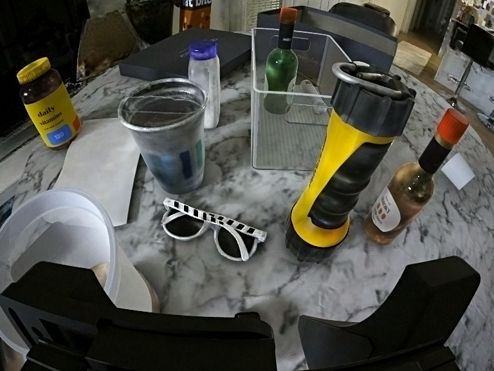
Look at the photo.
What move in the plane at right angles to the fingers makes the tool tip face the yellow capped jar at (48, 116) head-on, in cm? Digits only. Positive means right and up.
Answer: -32.2, +13.3
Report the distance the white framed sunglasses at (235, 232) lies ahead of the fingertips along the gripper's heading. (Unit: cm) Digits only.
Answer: 12.7
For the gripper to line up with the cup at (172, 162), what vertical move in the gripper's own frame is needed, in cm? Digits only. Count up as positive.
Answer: +6.7
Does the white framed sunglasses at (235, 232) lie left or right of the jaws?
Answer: left
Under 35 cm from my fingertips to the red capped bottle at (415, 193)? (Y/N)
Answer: Y
